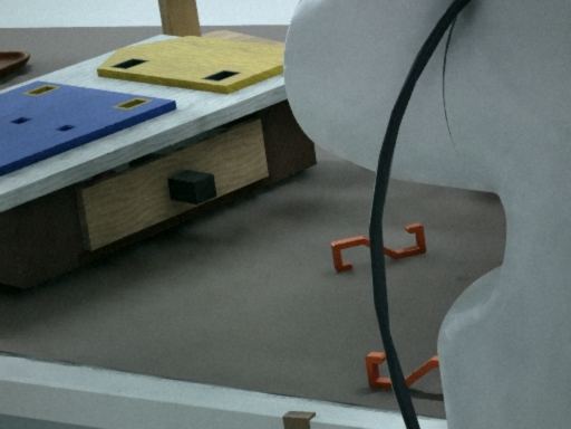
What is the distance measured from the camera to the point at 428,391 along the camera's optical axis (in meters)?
1.286

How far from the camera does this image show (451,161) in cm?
97.6

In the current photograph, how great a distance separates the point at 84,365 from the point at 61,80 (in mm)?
427

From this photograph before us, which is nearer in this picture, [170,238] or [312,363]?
[312,363]

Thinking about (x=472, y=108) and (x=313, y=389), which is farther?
(x=313, y=389)

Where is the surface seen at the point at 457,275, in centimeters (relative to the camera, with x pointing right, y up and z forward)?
(11.5, -4.1, 147.0)

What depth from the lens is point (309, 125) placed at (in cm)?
103.8

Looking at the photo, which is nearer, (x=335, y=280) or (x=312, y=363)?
(x=312, y=363)

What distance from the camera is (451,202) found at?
5.326 feet

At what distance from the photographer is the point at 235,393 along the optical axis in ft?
4.364

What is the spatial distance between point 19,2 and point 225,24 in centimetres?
41.9

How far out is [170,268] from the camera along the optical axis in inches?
61.83

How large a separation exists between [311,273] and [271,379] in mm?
189

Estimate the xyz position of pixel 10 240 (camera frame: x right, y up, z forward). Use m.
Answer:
(-0.193, -0.018, 1.549)

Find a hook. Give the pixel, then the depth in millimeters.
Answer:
[370,365], 1296 millimeters

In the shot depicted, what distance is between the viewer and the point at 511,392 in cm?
98.6

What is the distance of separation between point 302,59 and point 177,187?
1.997 ft

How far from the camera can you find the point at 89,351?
143.0cm
